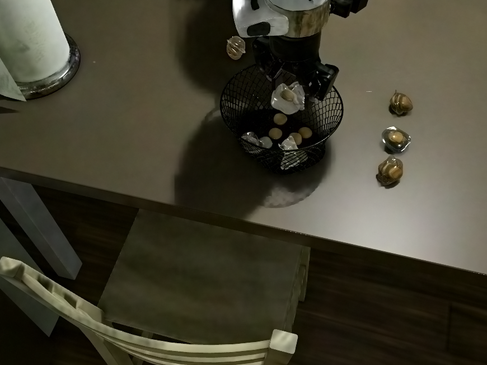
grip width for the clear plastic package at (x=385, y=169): 4.8 centimeters
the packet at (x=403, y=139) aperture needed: 4.6 centimeters
